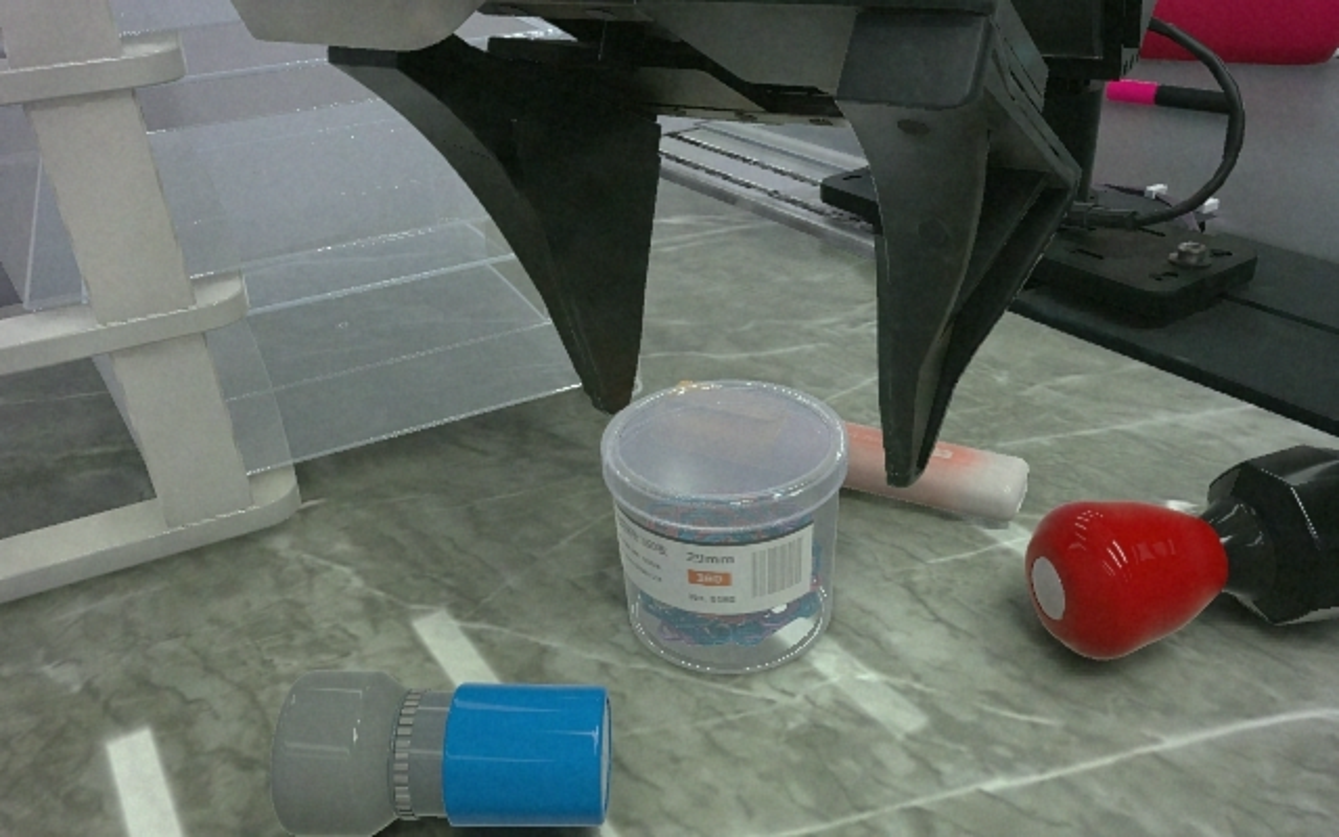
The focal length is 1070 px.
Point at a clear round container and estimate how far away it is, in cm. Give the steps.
Position in the image: (724, 620)
Opposite edges: (625, 586), (832, 580)
Apparent span = sqrt((832 - 625)^2 + (586 - 580)^2) = 207 px
Actual span: about 5.1 cm
Distance = focal length * actual span / apparent span = 1070 * 5.1 / 207 = 26.4 cm
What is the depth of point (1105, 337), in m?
0.410
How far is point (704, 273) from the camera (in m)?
0.494
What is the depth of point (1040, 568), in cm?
25.3
